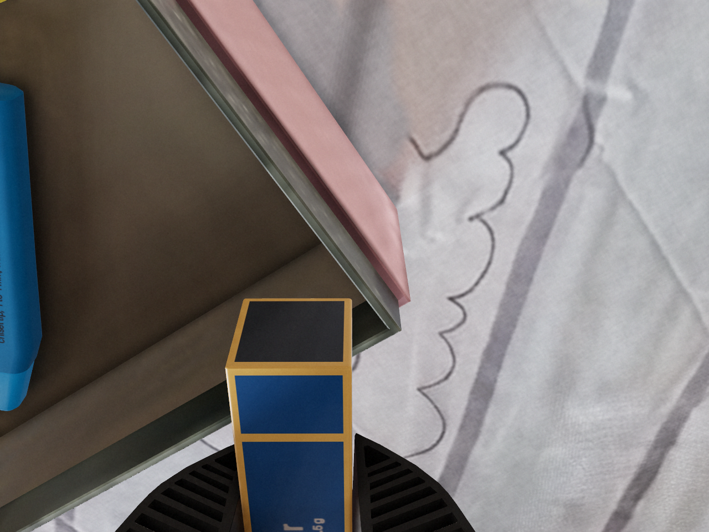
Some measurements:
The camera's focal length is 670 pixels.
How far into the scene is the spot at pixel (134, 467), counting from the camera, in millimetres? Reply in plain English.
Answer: 150 millimetres from the camera.
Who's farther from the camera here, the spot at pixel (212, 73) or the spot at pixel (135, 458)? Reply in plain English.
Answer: My answer is the spot at pixel (135, 458).
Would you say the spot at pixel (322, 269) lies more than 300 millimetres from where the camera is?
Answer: No
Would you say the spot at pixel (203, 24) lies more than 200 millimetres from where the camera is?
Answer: No
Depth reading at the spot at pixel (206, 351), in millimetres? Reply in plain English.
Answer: 177 millimetres or so.
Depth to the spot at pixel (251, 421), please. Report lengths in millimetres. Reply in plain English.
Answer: I'd say 101 millimetres.
